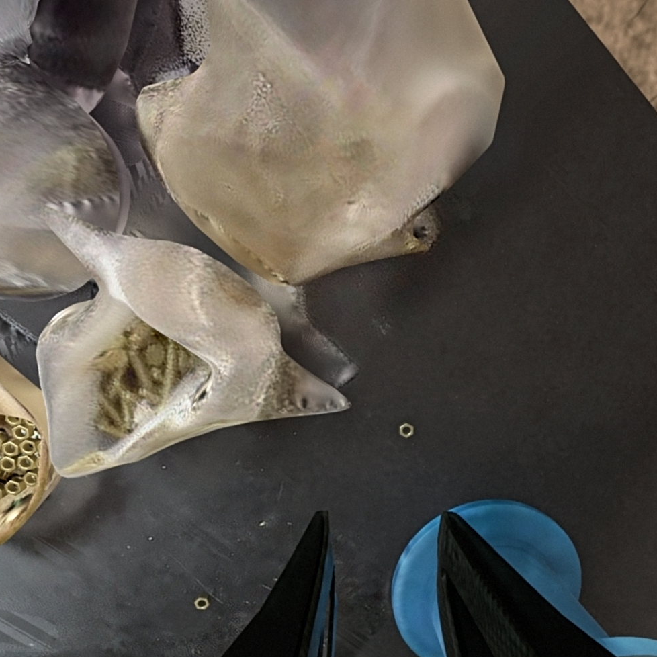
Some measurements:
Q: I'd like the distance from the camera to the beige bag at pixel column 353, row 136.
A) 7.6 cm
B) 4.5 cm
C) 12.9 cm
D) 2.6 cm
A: C)
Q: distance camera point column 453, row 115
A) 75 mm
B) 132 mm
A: B)
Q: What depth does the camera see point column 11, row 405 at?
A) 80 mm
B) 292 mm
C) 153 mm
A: C)
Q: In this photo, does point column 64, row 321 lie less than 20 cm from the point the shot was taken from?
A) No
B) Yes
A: B)
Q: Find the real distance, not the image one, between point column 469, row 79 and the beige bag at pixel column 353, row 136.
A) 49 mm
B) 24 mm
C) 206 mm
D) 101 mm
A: A)
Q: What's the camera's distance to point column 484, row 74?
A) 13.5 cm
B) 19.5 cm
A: A)
